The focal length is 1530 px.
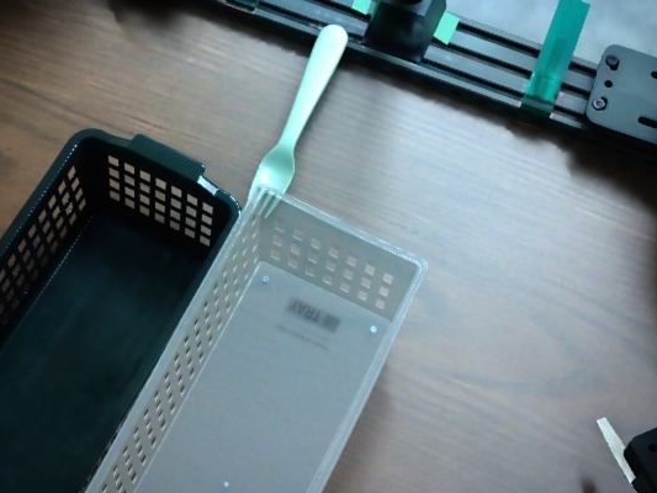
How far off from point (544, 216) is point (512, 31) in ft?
3.201

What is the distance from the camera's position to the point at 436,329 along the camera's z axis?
1.064 meters

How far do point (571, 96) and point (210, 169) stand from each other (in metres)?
0.271

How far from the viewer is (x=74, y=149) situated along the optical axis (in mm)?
1006

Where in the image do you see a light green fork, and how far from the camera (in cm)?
(281, 176), 110.0 cm

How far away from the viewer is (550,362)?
1.059 meters

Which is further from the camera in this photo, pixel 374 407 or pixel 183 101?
pixel 183 101

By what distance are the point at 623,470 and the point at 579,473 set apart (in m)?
0.049

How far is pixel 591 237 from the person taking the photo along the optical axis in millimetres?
1100

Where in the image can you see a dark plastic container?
[46,361]

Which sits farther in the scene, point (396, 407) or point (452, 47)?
point (452, 47)

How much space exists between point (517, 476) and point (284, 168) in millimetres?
275

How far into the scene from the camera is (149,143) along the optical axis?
1.005 m

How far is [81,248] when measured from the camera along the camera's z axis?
106.7cm

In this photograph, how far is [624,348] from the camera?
106.7 centimetres

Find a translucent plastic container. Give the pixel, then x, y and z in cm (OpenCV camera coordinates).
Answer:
(301, 397), at (-1.8, 10.2, 103.3)

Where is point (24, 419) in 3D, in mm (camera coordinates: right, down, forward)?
(-202, 115, 1015)

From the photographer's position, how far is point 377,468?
102.1 centimetres

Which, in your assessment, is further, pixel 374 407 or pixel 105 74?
pixel 105 74

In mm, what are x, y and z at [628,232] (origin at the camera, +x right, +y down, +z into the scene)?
(217, -10, 1104)
